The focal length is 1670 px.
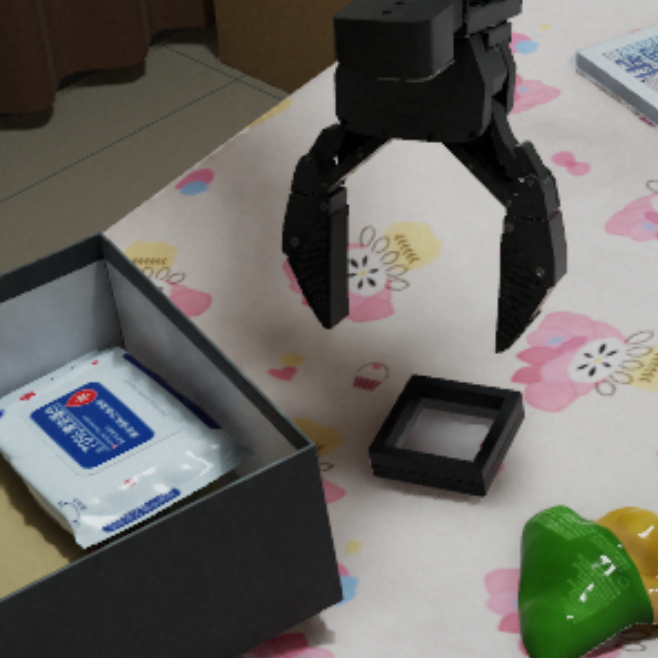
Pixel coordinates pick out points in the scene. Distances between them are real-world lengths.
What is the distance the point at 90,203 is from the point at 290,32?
407 millimetres

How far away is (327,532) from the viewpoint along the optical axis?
82.5cm

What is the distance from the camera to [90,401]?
3.049 ft

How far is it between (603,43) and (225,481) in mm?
526

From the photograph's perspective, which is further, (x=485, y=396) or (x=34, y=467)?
(x=485, y=396)

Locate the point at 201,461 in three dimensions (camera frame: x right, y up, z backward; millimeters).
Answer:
(-67, -69, -876)

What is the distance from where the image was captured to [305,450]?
2.585 ft

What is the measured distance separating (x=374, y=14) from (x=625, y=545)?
0.304 meters

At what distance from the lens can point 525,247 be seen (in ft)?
2.829

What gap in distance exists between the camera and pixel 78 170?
2413mm

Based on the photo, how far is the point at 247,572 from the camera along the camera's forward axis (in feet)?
2.648

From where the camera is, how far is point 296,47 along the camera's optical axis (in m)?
2.484

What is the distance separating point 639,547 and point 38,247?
1.516m

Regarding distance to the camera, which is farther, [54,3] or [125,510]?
[54,3]

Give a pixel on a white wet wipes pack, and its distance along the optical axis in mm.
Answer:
(134,441), 890 mm

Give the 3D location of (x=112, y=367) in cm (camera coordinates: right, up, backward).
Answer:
(-12.4, -2.2, -95.5)

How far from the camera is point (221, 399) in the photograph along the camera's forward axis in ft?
2.916
